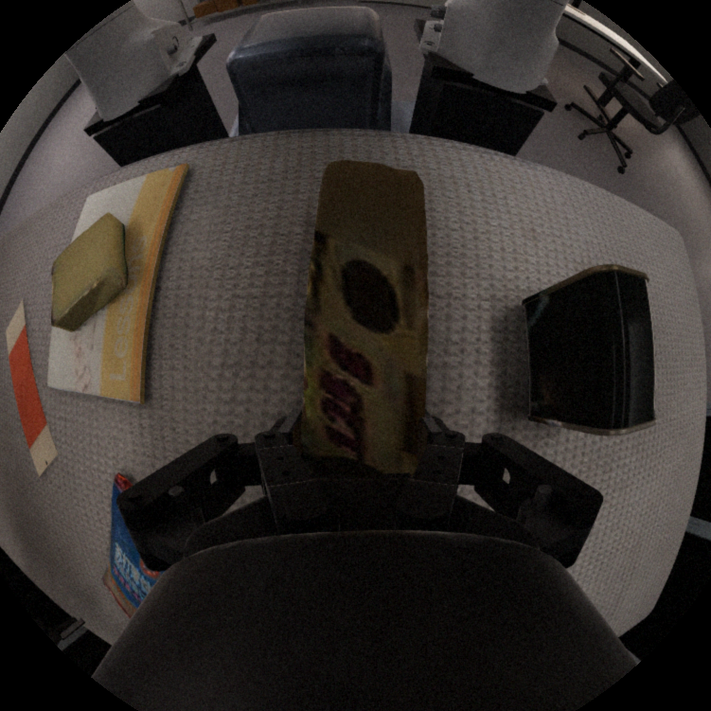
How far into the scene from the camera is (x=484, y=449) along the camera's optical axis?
3.97 inches

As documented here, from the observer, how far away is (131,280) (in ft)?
0.584

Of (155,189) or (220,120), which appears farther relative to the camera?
(220,120)

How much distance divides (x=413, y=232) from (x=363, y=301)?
0.044 m

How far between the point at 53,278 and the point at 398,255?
29.0 centimetres

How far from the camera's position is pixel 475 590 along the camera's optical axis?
0.017 m

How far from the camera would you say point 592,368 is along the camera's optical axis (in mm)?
110

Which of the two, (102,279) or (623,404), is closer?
(623,404)

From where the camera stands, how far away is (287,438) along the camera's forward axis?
0.117m

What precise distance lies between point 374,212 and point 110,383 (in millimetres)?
227

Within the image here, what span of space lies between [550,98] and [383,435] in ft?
1.436

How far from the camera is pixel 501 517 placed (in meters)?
0.057

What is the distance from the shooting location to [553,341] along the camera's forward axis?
144 mm

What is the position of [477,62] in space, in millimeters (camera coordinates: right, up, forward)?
(138, 330, 184)

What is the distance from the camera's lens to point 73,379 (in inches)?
6.66

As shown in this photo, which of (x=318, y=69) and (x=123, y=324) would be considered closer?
(x=123, y=324)

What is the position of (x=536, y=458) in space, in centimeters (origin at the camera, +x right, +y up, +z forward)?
(6.2, -3.6, 8.2)
